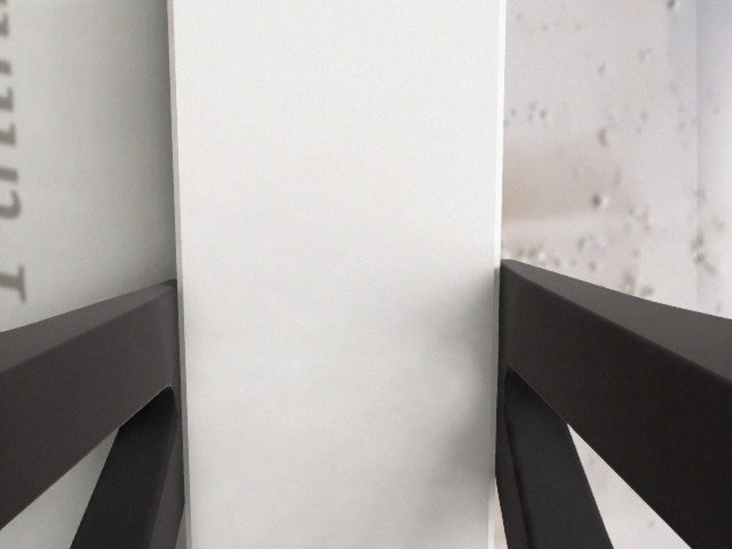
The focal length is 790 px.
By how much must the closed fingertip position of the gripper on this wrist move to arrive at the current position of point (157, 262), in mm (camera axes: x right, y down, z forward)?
(-23, -7, 2)

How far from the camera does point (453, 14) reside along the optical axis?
82 mm

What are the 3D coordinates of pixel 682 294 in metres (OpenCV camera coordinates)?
(0.111, 0.007, 0.278)

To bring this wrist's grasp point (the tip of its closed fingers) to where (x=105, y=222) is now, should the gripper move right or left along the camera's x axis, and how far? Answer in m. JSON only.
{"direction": "left", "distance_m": 0.029}

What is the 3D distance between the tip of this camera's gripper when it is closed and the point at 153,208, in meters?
0.027

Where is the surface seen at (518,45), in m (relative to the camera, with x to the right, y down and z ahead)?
(0.051, -0.077, 0.267)

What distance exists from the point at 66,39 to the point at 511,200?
0.195 meters

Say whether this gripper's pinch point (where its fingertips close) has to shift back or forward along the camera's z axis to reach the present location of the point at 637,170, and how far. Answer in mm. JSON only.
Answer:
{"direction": "forward", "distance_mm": 176}

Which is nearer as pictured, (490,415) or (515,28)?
(490,415)

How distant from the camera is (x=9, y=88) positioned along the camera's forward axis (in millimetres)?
96

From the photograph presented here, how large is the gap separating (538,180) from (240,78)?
0.202 meters

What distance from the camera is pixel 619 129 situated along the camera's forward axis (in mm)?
272

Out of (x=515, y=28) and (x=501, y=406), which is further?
(x=515, y=28)

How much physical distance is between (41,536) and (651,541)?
23.7 cm

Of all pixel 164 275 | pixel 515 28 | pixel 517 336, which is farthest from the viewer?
pixel 515 28

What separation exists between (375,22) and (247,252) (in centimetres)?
2.7

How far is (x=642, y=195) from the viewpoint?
0.274m

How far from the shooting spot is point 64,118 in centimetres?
9.7

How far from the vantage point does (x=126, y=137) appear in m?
0.097

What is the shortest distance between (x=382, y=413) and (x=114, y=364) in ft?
0.104

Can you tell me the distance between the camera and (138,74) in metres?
0.096

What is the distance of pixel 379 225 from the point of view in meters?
0.085

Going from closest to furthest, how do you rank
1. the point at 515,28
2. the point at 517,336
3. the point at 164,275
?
the point at 517,336
the point at 164,275
the point at 515,28

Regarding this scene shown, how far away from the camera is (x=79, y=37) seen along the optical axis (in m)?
0.096

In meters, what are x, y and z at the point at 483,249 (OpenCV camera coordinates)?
(0.013, -0.003, 0.085)
